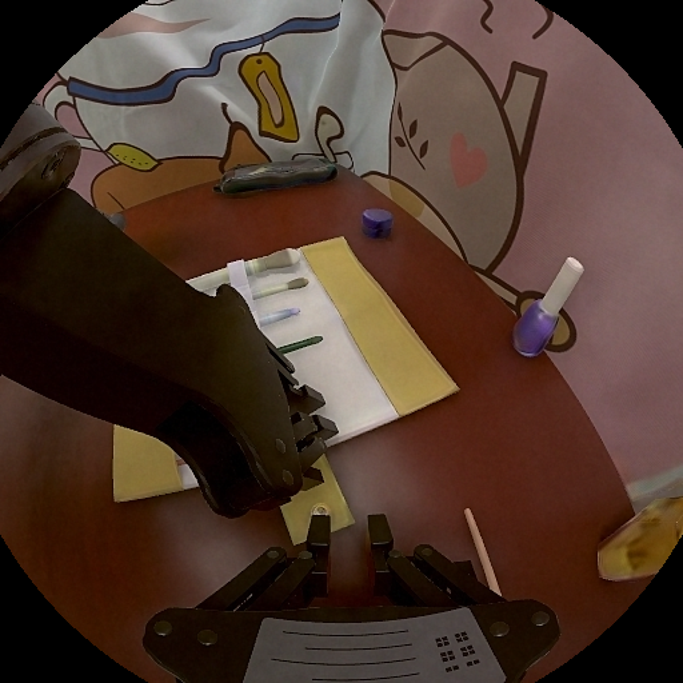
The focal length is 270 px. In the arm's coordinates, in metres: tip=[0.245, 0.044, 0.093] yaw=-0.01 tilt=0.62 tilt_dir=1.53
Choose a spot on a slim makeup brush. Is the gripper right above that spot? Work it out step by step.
Slim makeup brush: pixel (271, 291)
Going straight down, the gripper lands at: (345, 529)
Gap right in the picture ≈ -0.058 m
Gap up in the picture ≈ 0.164 m
Picture right, in the arm's axes = (cos(yaw), sin(yaw)) = (cos(-0.01), sin(-0.01)) = (1.000, -0.010)
Picture up, in the arm's axes = (-sin(yaw), cos(yaw)) = (0.010, 1.000)
Move = gap right × picture right + gap up × picture up = -0.058 × (1.000, -0.010) + 0.164 × (0.010, 1.000) = (-0.056, 0.165) m
New position = tip + move = (0.245, 0.044) + (-0.056, 0.165) = (0.189, 0.209) m
Length of the move = √((-0.056)² + 0.165²) = 0.174 m
Lined up (within 0.02 m)? 0.174 ≥ 0.02, so no
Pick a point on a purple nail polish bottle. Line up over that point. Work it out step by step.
Purple nail polish bottle: pixel (535, 320)
Going straight down, the gripper lands at: (345, 529)
Gap right in the picture ≈ 0.138 m
Gap up in the picture ≈ 0.114 m
Picture right, in the arm's axes = (cos(yaw), sin(yaw)) = (cos(-0.01), sin(-0.01)) = (1.000, -0.010)
Picture up, in the arm's axes = (-sin(yaw), cos(yaw)) = (0.010, 1.000)
Move = gap right × picture right + gap up × picture up = 0.138 × (1.000, -0.010) + 0.114 × (0.010, 1.000) = (0.139, 0.113) m
New position = tip + move = (0.245, 0.044) + (0.139, 0.113) = (0.384, 0.157) m
Length of the move = √(0.139² + 0.113²) = 0.179 m
Lined up to begin with (within 0.02 m)? 0.179 ≥ 0.02, so no
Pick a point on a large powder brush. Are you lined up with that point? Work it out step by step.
Large powder brush: pixel (291, 255)
Going straight down, the gripper lands at: (345, 529)
Gap right in the picture ≈ -0.046 m
Gap up in the picture ≈ 0.206 m
Picture right, in the arm's axes = (cos(yaw), sin(yaw)) = (cos(-0.01), sin(-0.01)) = (1.000, -0.010)
Picture up, in the arm's axes = (-sin(yaw), cos(yaw)) = (0.010, 1.000)
Move = gap right × picture right + gap up × picture up = -0.046 × (1.000, -0.010) + 0.206 × (0.010, 1.000) = (-0.044, 0.206) m
New position = tip + move = (0.245, 0.044) + (-0.044, 0.206) = (0.201, 0.250) m
Length of the move = √((-0.044)² + 0.206²) = 0.211 m
Lined up (within 0.02 m)? 0.211 ≥ 0.02, so no
